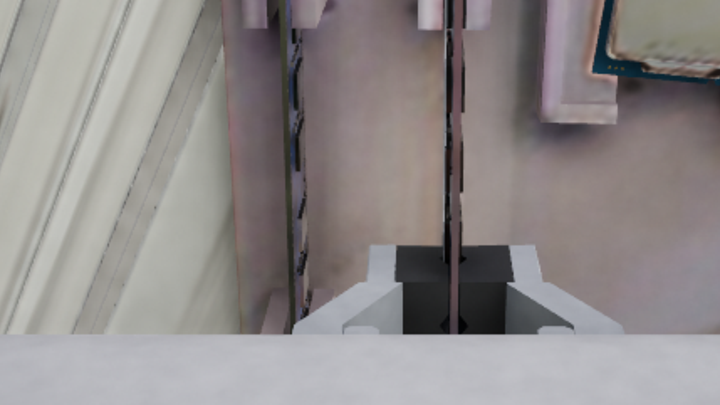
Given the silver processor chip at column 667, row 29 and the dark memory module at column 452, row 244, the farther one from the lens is the silver processor chip.
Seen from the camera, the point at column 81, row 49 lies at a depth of 27.9 centimetres.
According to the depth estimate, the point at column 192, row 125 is 28.6 centimetres from the camera.
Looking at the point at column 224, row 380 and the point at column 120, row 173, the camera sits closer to the point at column 224, row 380.
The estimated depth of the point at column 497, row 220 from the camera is 28.4 centimetres.
